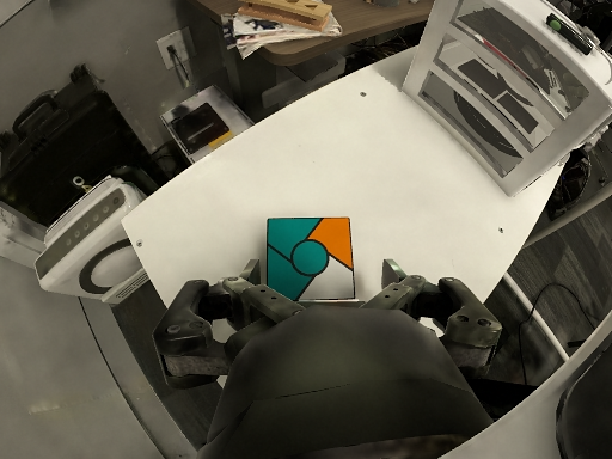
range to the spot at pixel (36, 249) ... 69.7 cm
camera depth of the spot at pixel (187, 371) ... 9.6 cm
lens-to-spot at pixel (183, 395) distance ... 86.2 cm
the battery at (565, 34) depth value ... 13.6 cm
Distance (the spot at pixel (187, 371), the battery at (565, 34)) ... 36.3 cm
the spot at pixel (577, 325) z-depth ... 95.7 cm
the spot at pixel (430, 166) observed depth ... 28.5 cm
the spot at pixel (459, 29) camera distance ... 20.2 cm
